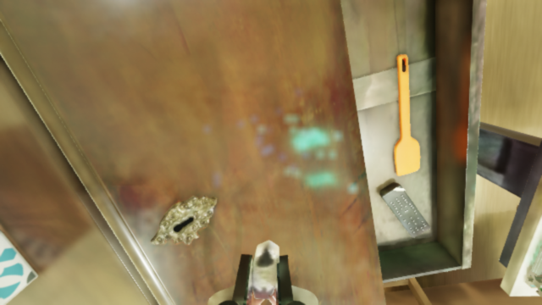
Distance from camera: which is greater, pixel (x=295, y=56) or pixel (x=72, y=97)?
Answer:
Pixel (x=295, y=56) is more distant.
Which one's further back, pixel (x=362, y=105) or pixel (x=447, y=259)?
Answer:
pixel (x=447, y=259)
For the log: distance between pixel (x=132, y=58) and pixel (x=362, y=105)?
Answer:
Looks like 0.439 m.
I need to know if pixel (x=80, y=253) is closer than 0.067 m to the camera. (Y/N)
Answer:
N
